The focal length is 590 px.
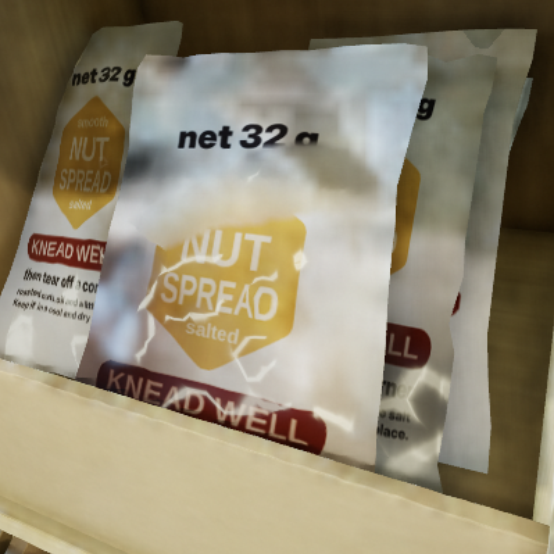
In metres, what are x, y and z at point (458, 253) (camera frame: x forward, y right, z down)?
(0.126, 0.038, -0.005)

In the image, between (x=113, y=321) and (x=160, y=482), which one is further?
(x=113, y=321)

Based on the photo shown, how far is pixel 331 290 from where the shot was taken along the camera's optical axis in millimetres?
115

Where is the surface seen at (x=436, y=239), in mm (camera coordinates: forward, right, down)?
(127, 34, -8)

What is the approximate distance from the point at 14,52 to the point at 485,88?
0.426 feet

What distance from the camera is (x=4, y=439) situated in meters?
0.111

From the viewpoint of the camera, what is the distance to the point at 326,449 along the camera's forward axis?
0.346ft

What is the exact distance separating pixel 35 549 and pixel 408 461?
0.156 m

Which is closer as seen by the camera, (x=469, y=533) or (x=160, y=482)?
(x=469, y=533)

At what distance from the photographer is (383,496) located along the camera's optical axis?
0.071 metres

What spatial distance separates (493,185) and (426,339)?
47 mm

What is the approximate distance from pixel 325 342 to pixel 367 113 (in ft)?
0.158

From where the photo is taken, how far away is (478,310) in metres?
0.132

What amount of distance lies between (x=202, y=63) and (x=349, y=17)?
65mm

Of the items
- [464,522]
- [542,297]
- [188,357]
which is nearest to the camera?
[464,522]

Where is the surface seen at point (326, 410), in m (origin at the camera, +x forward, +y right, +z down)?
(0.107, 0.009, 0.024)

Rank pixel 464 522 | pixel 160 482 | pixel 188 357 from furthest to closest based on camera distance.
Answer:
1. pixel 188 357
2. pixel 160 482
3. pixel 464 522

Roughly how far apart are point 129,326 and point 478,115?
0.299 ft

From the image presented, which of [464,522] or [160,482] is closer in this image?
[464,522]

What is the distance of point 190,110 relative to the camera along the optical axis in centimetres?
13.9

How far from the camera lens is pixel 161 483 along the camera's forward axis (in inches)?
3.66

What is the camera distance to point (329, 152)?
0.121m

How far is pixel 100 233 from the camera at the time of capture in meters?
0.154
